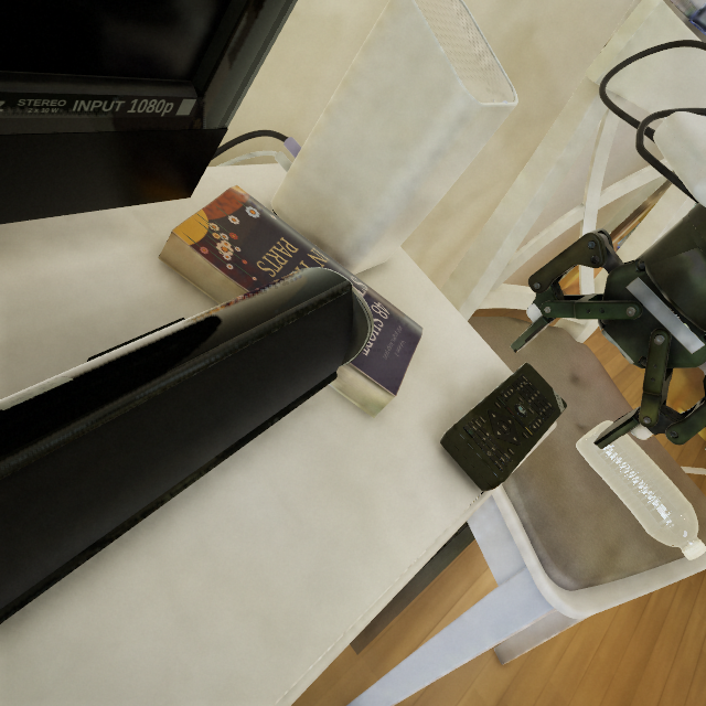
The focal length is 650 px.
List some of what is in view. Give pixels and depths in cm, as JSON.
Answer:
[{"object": "black remote control", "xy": [482, 453], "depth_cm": 47.3}, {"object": "white rounded box", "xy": [409, 76], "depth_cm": 45.6}, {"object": "translucent plastic bottle", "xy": [624, 459], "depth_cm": 82.4}, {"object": "black soundbar", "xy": [234, 371], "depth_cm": 31.3}, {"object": "white chair", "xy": [514, 218], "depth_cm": 81.6}]

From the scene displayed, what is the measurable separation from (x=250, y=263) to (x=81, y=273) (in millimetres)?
112

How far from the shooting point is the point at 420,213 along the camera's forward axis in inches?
21.80

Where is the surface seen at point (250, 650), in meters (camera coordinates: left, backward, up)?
(0.049, -0.315, -0.144)

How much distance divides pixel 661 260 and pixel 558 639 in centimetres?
117.4

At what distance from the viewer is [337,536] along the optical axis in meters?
0.386

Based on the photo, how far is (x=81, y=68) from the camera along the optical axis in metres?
0.308

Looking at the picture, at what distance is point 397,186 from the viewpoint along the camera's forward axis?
0.491 metres

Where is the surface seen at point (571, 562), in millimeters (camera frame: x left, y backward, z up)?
(-246, -732, -235)

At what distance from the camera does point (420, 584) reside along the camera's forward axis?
4.047 feet

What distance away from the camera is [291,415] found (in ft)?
1.404

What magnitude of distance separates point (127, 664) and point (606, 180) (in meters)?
1.828

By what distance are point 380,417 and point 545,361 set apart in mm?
597

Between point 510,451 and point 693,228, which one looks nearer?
point 693,228

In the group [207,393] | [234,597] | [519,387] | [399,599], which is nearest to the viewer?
[207,393]

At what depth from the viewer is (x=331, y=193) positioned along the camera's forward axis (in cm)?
52.2

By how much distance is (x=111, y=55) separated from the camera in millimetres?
314

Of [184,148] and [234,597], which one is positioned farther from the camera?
[184,148]
